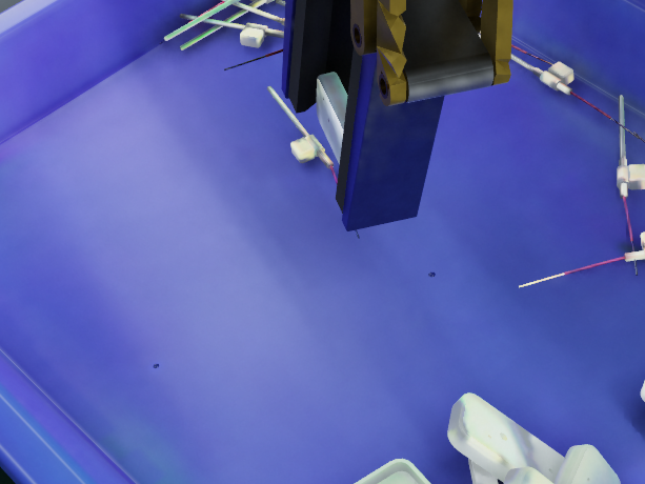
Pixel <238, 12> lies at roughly 62 centimetres from the camera.
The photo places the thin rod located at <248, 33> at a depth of 61 centimetres.
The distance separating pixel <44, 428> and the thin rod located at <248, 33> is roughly 20 centimetres.
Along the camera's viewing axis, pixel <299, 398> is 49 centimetres out.
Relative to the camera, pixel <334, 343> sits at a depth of 50 centimetres.
